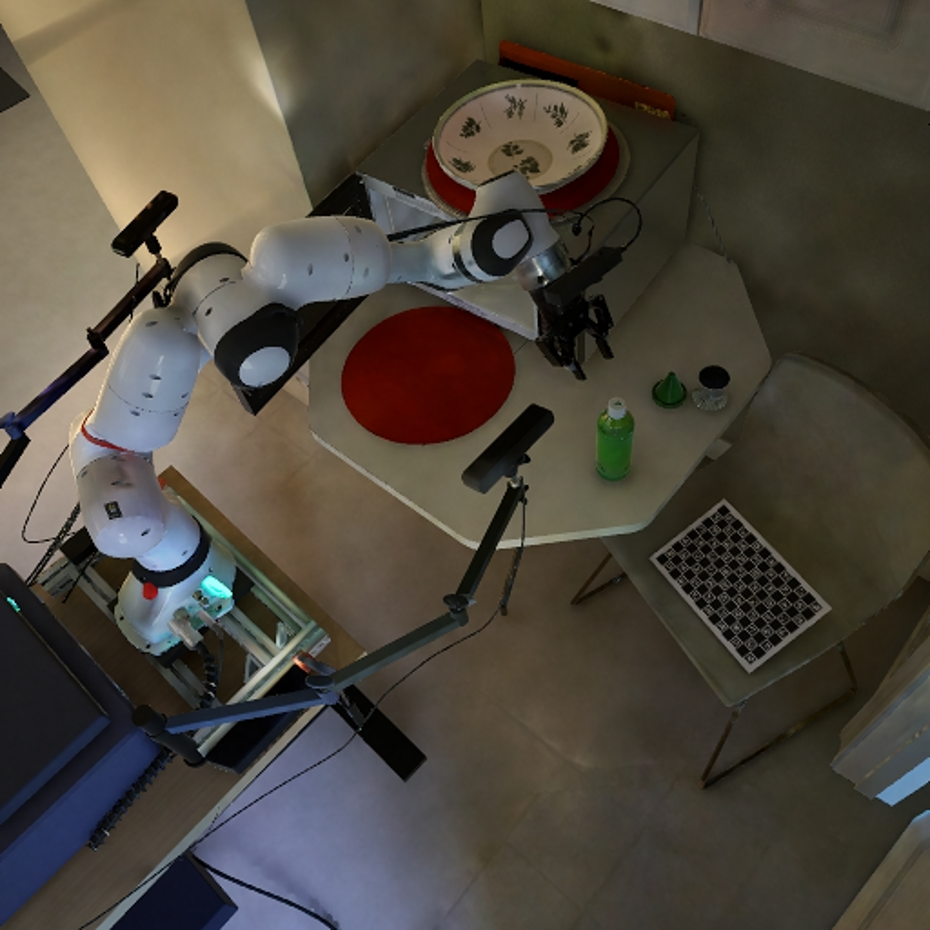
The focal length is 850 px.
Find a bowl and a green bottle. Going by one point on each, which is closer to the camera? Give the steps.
Bowl: pixel (518, 128), depth: about 170.0 cm
Green bottle: pixel (609, 440), depth: about 149.6 cm
Comparison: 149.6 < 170.0
Closer: green bottle
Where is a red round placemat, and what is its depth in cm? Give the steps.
Pixel: (435, 380)
Edges: (341, 375), (515, 375)
Span in pixels = 515 - 341 = 174 px
True span: about 37.3 cm
Depth = focal length * true span / span in pixels = 850 * 37.3 / 174 = 182.2 cm
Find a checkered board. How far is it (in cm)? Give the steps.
Pixel: (747, 614)
Edges: (690, 525), (790, 640)
Span in pixels = sqrt((790 - 690)^2 + (640 - 525)^2) = 152 px
True span: about 29.7 cm
Depth = focal length * true span / span in pixels = 850 * 29.7 / 152 = 166.1 cm
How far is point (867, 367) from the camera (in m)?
1.84
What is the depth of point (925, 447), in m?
1.50
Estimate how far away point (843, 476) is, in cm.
166.1
